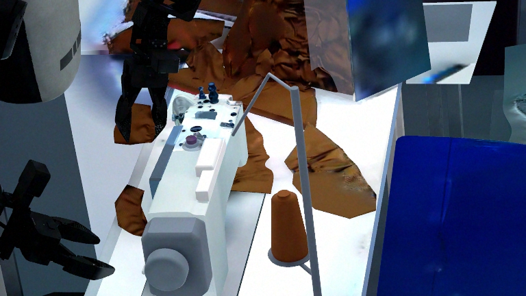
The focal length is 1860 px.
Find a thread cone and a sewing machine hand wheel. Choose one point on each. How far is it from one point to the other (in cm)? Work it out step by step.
Thread cone: pixel (290, 233), depth ≈ 312.7 cm
Sewing machine hand wheel: pixel (165, 270), depth ≈ 325.8 cm
Gap in the image plane ≈ 22.9 cm
Depth gap = 325.8 - 312.7 = 13.1 cm
Straight-line distance = sqrt(gap in the image plane^2 + depth gap^2) = sqrt(22.9^2 + 13.1^2) = 26.4 cm
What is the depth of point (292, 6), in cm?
407.6
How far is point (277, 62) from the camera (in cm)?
407.6
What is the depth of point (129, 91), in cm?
376.9
